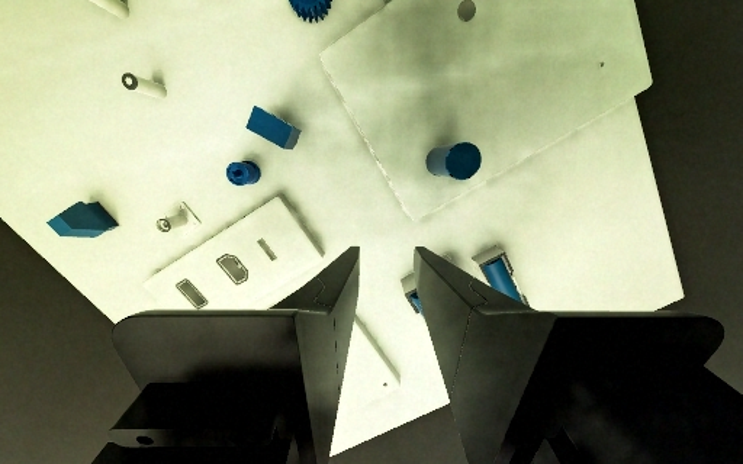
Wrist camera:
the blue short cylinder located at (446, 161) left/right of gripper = Right.
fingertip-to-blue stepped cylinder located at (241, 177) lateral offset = 8.3cm to the left.
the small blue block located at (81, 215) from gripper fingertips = 18.4cm.
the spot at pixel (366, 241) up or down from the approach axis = Down.
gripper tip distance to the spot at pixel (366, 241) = 6.0cm.
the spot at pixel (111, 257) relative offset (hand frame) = 18.8cm to the left, then 3.0cm down, then 5.2cm forward.
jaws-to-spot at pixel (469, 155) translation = 3.6cm to the right, then 4.3cm up, then 1.4cm forward.
